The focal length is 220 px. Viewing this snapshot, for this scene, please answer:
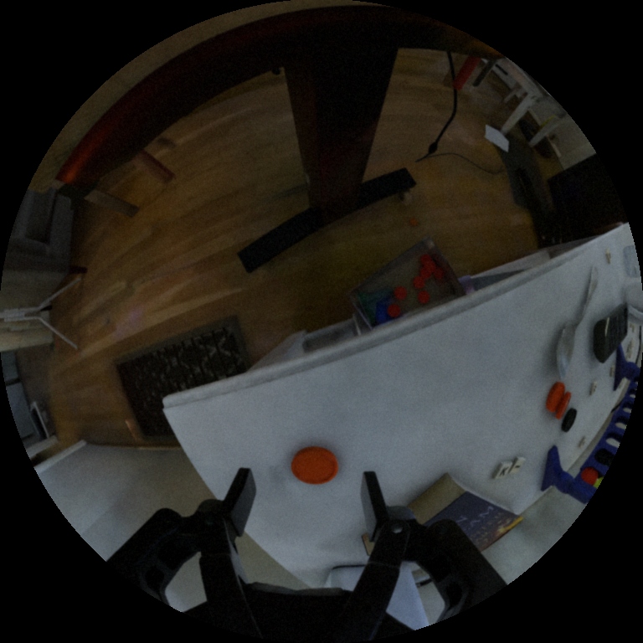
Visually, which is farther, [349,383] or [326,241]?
[326,241]

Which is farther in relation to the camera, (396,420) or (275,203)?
(275,203)

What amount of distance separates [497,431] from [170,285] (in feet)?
3.30

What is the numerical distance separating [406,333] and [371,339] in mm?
23

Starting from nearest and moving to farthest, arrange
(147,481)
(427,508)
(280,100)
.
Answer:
(427,508), (147,481), (280,100)

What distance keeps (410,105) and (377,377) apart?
4.292 feet

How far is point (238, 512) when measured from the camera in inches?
2.84

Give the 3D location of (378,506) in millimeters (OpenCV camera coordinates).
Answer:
(25, 83, 73)

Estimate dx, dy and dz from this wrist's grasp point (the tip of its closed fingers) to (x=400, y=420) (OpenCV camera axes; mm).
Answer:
(61, -25, 24)

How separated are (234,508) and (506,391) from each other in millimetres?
203

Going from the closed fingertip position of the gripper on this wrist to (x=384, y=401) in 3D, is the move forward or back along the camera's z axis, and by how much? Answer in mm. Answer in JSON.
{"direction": "forward", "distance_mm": 24}

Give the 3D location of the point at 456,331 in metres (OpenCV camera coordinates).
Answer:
(0.090, 0.007, 0.129)

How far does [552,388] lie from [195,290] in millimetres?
957

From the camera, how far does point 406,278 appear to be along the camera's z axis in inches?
21.11

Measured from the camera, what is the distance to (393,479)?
5.35 inches

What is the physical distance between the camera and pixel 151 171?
0.17 m

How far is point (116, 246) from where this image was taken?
0.73 meters

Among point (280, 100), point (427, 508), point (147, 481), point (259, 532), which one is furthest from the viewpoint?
point (280, 100)

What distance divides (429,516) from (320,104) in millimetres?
420

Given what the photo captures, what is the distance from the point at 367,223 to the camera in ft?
2.37

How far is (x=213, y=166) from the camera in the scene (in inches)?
27.85

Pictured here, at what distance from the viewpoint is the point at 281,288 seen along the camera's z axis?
74.1cm

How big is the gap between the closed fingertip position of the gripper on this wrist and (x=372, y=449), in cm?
5.0

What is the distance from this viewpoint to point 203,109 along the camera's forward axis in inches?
26.65

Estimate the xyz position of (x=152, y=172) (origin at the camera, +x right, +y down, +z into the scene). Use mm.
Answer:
(-202, -178, 169)

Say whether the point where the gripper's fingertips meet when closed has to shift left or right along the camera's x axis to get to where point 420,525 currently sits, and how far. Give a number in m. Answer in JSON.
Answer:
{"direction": "right", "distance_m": 0.051}

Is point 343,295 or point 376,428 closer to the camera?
point 376,428
